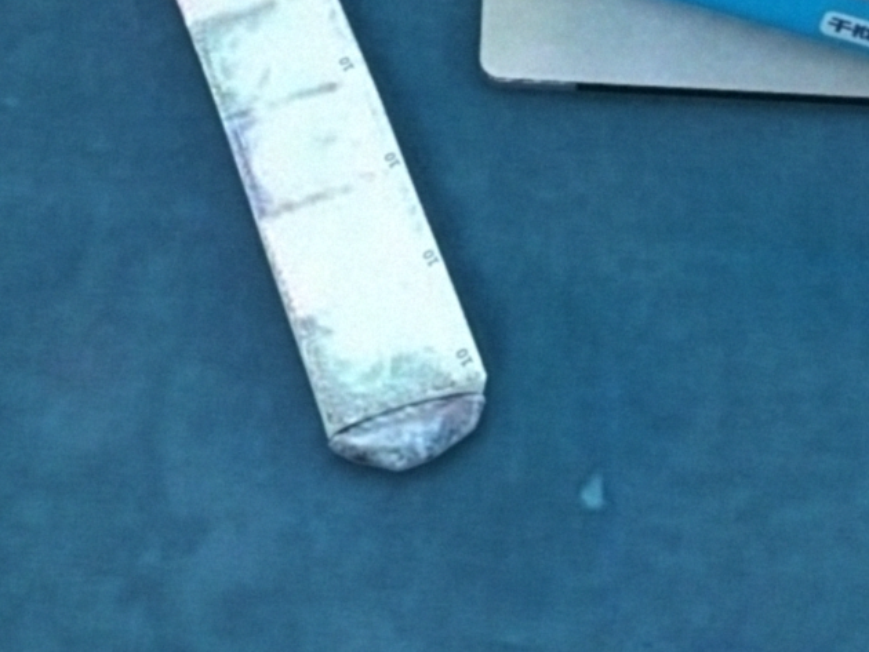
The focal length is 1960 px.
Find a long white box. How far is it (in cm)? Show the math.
Position in the image: (262, 48)
Edges: (252, 212), (404, 160)
Apparent size = √((404 - 252)² + (212 - 160)²) = 161 px
Physical size ≈ 7.8 cm
Distance = focal length × physical size / apparent size = 1960 × 7.8 / 161 = 95.0 cm
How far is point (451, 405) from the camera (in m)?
0.910
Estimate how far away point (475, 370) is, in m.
0.915
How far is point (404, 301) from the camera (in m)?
0.925
